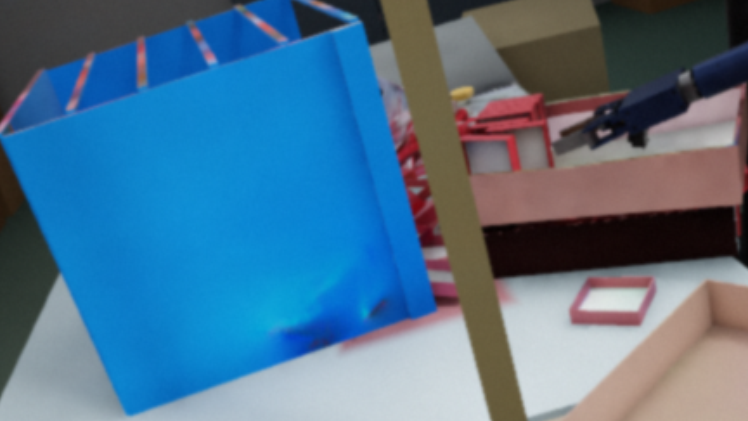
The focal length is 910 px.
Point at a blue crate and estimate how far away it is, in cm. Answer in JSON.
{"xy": [184, 246], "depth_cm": 121.3}
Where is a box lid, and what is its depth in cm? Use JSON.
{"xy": [617, 302], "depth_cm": 120.5}
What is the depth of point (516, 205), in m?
1.267
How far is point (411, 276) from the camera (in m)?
1.291
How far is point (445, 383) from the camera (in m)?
1.146
